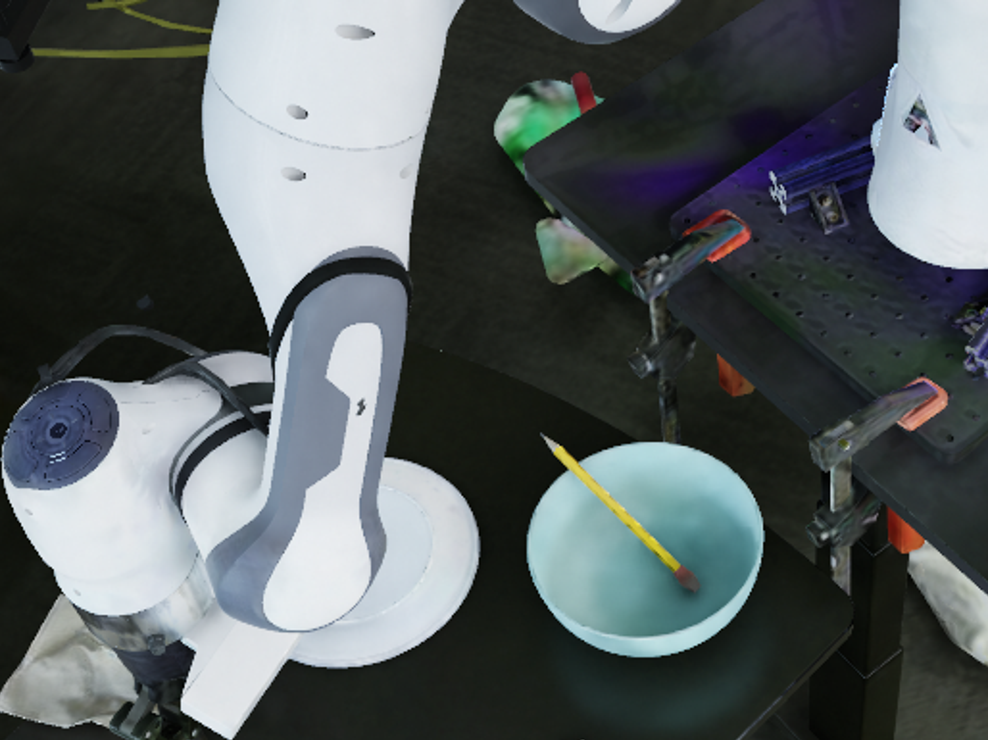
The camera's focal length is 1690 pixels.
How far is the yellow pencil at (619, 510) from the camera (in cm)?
124.6
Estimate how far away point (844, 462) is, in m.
1.172
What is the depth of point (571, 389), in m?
2.264
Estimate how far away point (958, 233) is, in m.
1.184
